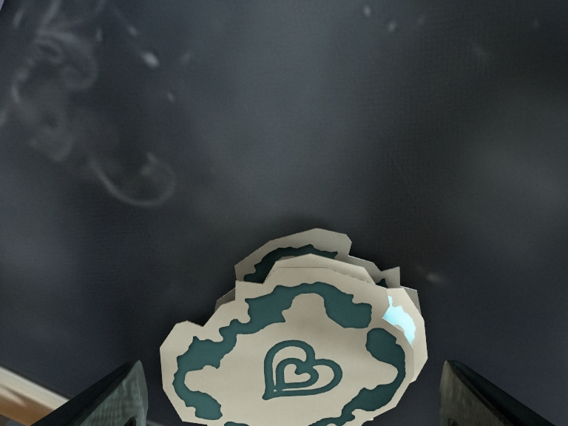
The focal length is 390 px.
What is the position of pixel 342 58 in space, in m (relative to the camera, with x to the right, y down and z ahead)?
(0.012, -0.032, 0.081)

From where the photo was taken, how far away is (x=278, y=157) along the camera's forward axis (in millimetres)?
89

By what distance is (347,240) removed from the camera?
0.09 metres

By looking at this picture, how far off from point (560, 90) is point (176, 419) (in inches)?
5.21

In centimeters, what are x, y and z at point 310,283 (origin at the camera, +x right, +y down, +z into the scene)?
(0.6, 1.7, 9.2)

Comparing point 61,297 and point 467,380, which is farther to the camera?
point 61,297

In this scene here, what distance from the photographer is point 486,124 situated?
0.09m

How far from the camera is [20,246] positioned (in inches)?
3.84

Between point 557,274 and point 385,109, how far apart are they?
0.206 ft

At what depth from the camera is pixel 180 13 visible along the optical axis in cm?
7.8

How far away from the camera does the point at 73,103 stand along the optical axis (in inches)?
3.34

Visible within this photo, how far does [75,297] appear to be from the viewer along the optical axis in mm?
103

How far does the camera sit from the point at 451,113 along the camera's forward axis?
0.279ft

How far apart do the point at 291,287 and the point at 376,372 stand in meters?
0.03

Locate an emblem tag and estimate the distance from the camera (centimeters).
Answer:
[353, 377], 10.3 centimeters

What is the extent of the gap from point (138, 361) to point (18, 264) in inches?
1.57
